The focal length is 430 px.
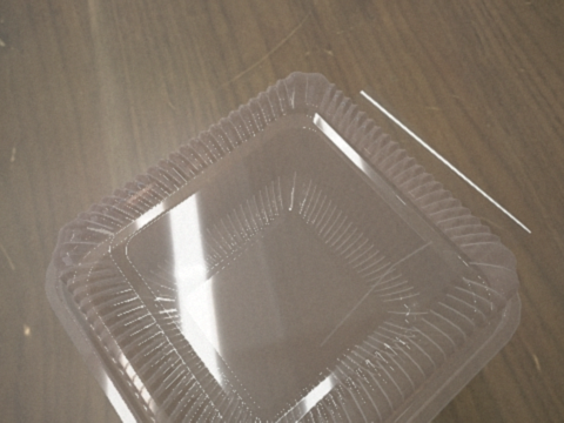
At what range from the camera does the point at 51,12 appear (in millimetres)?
253

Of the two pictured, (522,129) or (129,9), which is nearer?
(522,129)

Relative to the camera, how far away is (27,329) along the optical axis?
0.606ft

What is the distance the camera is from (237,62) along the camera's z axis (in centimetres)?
24.2

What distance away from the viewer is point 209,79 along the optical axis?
237 millimetres

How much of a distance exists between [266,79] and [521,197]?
14.6cm

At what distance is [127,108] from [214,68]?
53 mm

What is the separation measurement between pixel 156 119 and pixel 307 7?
11.6 centimetres

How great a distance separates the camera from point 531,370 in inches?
7.29

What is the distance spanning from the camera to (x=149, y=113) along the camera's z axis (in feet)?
0.748

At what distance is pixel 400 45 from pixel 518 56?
0.068 metres

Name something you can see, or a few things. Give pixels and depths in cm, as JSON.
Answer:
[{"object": "clear clamshell container", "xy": [282, 301], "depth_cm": 10.8}]

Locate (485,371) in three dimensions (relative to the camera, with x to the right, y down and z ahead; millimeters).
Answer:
(87, 68, 184)

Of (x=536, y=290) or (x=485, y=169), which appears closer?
(x=536, y=290)

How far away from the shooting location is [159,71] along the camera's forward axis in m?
0.239

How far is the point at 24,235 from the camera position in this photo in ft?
0.658

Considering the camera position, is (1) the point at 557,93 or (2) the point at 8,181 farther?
(1) the point at 557,93

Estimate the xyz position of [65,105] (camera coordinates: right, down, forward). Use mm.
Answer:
(-118, -58, 228)
